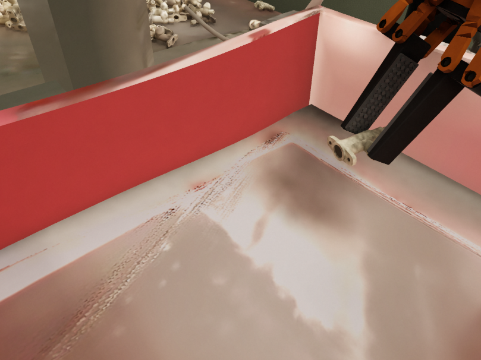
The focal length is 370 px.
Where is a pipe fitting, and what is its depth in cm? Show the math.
Location: (168, 38)
Edges: (155, 29), (174, 42)
Span in the image = √((174 - 155)² + (42 - 29)²) = 23 px
Real span ≈ 4.2 cm
Depth = focal length · real span / span in the image = 370 · 4.2 / 23 = 67.6 cm
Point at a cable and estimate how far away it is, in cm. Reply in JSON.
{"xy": [218, 35], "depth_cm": 50.0}
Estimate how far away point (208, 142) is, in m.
0.393
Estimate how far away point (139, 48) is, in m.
0.431
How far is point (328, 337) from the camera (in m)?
0.257
